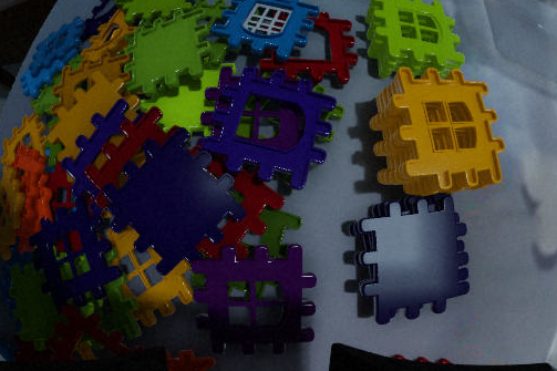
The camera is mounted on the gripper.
Am I, at my fingertips, closer than 40 centimeters to the small clear box at pixel (547, 40)? True or false?
True.
Left or right: which way must the jaws travel to line up with the spot at (480, 176)?
Right.
Please state the horizontal and vertical adjustment that aligns the gripper's axis with the spot at (216, 112).
Left by 1.6 centimeters, up by 9.8 centimeters.
Tell me the sideways distance I'd have to cover to line up with the spot at (216, 213).
Left by 1.5 centimeters.
Does the hand have to go higher or lower in its camera image to point at the spot at (480, 176)?
Up.
To center the gripper's aim on the spot at (216, 213), which vertical direction in the camera picture?
Up.
